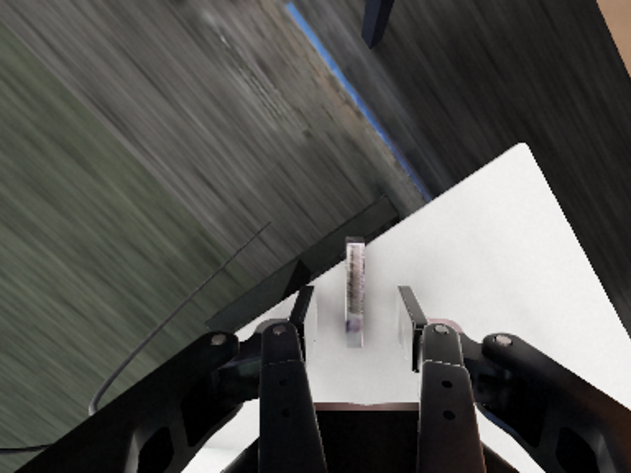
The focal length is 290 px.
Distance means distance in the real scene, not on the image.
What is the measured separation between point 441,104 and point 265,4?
50.8cm

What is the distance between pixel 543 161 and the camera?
2.462 ft

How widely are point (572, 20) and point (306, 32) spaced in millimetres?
667

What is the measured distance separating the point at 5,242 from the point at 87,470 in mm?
1298

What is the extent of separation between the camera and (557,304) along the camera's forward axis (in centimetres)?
14.1

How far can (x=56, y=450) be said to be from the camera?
0.06 meters

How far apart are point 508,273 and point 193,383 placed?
146mm

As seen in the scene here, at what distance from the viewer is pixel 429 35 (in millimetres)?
704

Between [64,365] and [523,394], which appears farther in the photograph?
[64,365]

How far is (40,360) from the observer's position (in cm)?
113.0

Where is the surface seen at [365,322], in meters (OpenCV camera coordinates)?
(0.029, 0.047, 0.157)

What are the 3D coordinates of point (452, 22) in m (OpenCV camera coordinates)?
(0.350, -0.537, 0.689)

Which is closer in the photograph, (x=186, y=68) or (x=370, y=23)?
(x=370, y=23)

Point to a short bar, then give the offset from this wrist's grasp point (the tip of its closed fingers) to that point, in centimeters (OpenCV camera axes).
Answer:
(354, 253), offset (-0.3, -2.6, -1.2)

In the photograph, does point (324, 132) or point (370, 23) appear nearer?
point (370, 23)

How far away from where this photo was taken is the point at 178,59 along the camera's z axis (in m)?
0.80

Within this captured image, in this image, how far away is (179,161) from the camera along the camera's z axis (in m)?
0.87

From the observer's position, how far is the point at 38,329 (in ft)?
3.58
